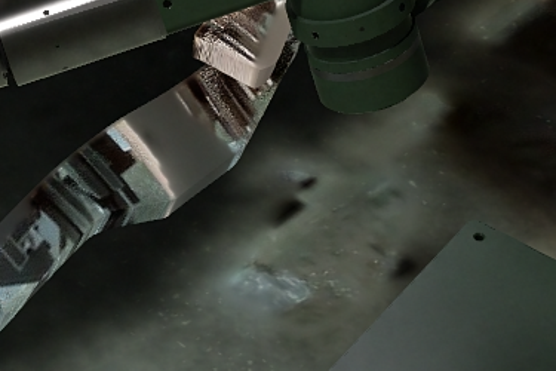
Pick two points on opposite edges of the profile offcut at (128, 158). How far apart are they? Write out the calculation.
True span ≈ 11.2 cm
Opposite edges: (107, 127), (167, 215)
Span in pixels = √((167 - 107)² + (215 - 127)²) = 107 px
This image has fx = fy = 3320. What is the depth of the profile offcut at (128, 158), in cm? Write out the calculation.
Distance = focal length · true span / span in pixels = 3320 · 11.2 / 107 = 347.5 cm
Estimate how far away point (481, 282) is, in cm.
335.8
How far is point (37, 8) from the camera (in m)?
2.363
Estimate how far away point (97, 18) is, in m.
2.359
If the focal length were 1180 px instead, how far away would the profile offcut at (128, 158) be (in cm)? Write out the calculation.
Distance = focal length · true span / span in pixels = 1180 · 11.2 / 107 = 123.5 cm
